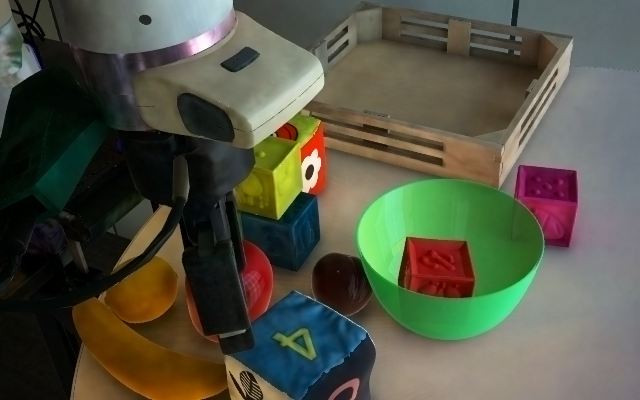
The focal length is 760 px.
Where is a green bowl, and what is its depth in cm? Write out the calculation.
Pixel: (497, 266)
Edges: (363, 214), (523, 294)
Size in pixels = sqrt((523 - 363)**2 + (294 - 214)**2) = 179 px
Actual size ~ 15.2 cm
Distance from the camera = focal length * actual size / size in pixels = 760 * 15.2 / 179 = 64.5 cm
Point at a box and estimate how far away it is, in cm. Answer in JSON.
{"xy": [464, 109], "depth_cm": 93.0}
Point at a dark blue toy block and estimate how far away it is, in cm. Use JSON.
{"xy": [296, 246], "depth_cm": 71.4}
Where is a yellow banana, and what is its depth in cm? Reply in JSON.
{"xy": [155, 378], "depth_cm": 59.0}
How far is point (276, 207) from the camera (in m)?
0.686
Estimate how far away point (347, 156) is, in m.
0.872
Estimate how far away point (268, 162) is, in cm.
68.4
